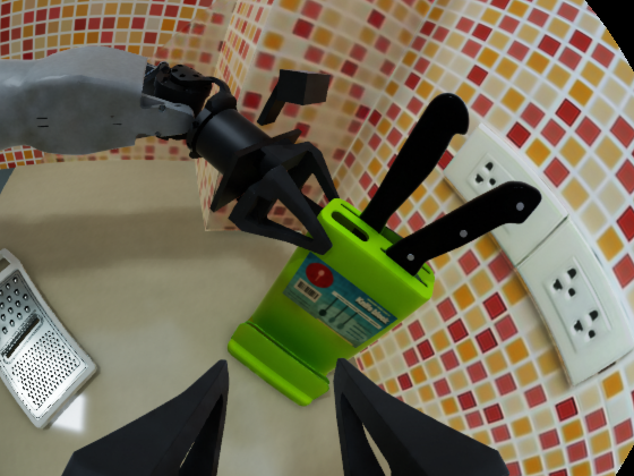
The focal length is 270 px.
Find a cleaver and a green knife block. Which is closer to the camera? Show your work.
Cleaver: at (427, 154), depth ≈ 16.8 cm
Green knife block: at (306, 314), depth ≈ 28.9 cm
Depths: 16.8 < 28.9
Answer: cleaver
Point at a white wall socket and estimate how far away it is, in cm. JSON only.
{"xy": [560, 298], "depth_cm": 13.4}
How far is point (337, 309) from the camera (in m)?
0.259
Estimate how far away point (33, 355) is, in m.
0.208
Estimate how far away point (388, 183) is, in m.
0.197
